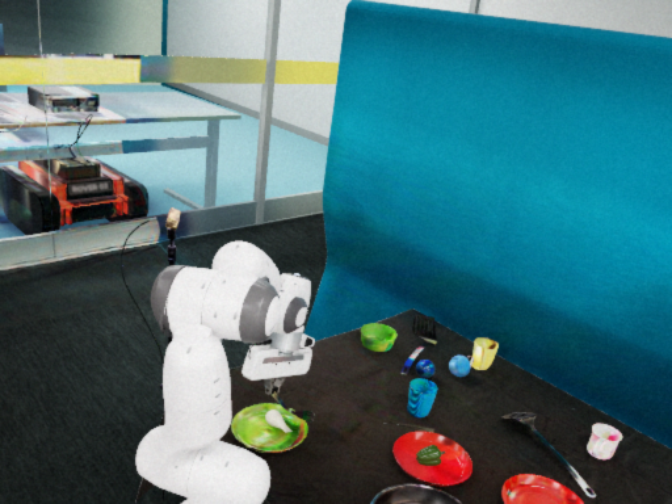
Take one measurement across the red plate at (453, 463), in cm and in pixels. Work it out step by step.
Real size ≈ 18.5 cm
Edges: (395, 458), (471, 458)
Size in the image = 471 - 395 = 76 px
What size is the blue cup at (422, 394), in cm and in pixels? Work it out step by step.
Real size ≈ 10.0 cm
Edges: (420, 417), (424, 379)
Size in the image = sqrt((424 - 420)^2 + (417 - 379)^2) = 38 px
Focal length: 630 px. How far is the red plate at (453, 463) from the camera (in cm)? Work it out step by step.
Depth = focal length * real size / size in the image = 630 * 18.5 / 76 = 153.4 cm
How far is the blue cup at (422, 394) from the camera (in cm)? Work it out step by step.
Depth = focal length * real size / size in the image = 630 * 10.0 / 38 = 165.8 cm
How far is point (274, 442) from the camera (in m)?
1.516
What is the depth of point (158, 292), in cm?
102.7
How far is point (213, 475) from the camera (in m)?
1.091
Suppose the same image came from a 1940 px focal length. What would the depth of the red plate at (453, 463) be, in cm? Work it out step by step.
Depth = focal length * real size / size in the image = 1940 * 18.5 / 76 = 472.2 cm
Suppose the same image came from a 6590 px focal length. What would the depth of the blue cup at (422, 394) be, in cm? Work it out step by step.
Depth = focal length * real size / size in the image = 6590 * 10.0 / 38 = 1734.2 cm
